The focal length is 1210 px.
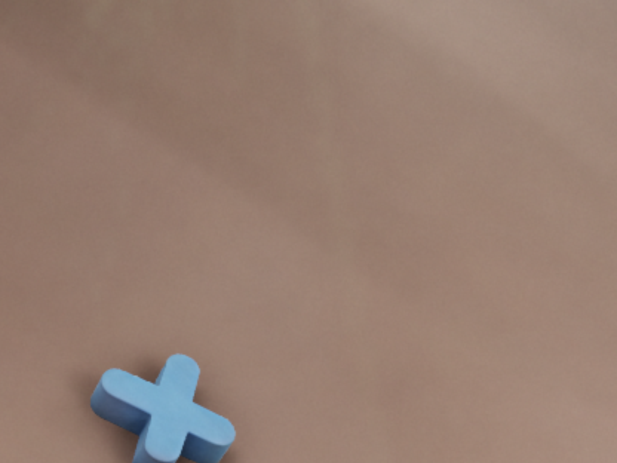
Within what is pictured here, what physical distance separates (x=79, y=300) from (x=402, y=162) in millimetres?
134

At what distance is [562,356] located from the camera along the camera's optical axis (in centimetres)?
33.7

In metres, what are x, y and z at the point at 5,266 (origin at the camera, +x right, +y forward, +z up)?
(-0.068, 0.268, -0.008)

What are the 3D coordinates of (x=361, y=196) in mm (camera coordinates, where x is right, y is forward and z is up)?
(15, 349, 10)

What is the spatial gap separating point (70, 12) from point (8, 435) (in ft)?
0.508

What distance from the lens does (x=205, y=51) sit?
1.206 feet

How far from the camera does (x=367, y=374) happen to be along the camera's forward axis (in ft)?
0.971

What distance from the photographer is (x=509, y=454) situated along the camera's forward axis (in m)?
0.298

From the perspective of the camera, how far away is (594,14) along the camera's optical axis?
20.49 inches

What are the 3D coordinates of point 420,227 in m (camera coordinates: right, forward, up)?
(0.032, 0.351, 0.001)

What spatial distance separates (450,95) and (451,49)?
1.23 inches

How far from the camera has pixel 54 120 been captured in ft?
1.024

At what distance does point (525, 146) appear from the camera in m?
0.413

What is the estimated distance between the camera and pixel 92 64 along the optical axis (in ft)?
1.106

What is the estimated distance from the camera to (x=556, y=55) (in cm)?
47.5
